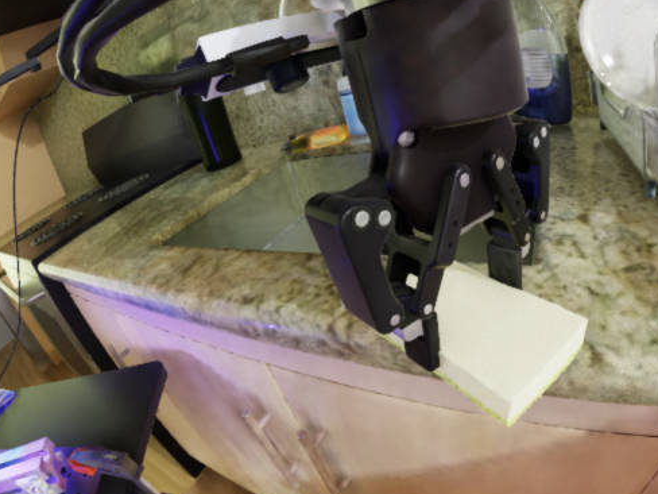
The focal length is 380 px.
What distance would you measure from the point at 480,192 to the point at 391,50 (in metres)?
0.08

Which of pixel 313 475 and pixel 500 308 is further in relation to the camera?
pixel 313 475

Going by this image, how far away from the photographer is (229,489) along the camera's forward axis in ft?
3.28

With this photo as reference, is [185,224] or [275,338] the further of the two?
[185,224]

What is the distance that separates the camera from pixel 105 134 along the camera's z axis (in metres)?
1.26

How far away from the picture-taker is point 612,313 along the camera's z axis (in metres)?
0.19

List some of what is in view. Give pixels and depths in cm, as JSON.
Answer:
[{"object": "cabinet door", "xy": [535, 482], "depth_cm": 27.9}, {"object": "sponge", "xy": [477, 323], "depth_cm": 18.8}]

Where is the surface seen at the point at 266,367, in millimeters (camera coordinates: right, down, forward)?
(-68, 131, 398)

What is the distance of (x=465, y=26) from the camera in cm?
10.5

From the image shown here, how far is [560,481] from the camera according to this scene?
26.1 centimetres

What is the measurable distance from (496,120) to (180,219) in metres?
0.54

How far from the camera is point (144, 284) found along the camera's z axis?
1.328 ft

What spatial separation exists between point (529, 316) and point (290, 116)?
83.9 centimetres

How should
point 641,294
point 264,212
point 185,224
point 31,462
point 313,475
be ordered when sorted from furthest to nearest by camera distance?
point 264,212 > point 185,224 > point 313,475 > point 31,462 > point 641,294

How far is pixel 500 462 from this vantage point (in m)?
0.29

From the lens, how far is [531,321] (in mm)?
177

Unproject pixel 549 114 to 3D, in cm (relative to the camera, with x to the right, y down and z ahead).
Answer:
(36.3, -22.4, 53.6)

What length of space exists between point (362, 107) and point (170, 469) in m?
1.39
